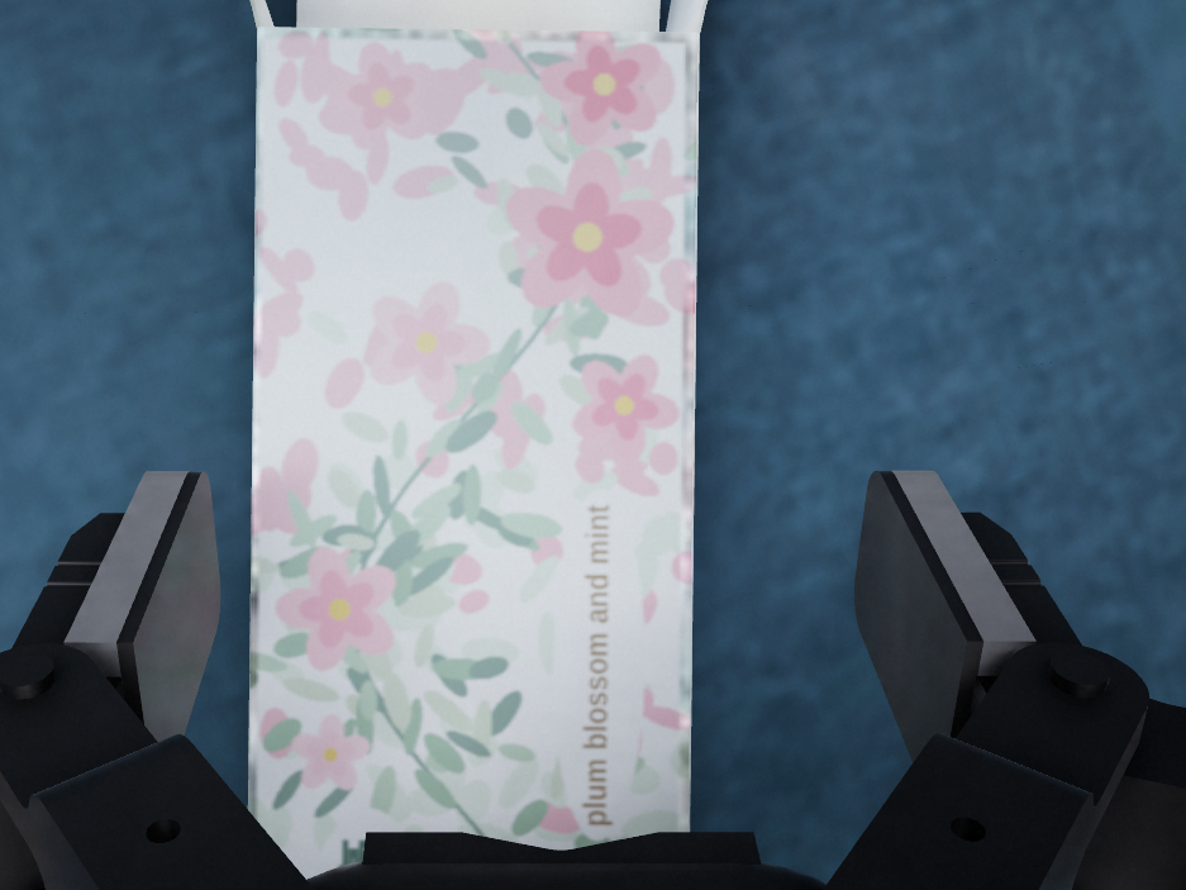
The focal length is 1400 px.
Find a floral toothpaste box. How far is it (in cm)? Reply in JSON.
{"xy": [480, 531], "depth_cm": 18.3}
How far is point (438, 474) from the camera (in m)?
0.183
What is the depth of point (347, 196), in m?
0.183
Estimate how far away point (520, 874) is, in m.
0.106
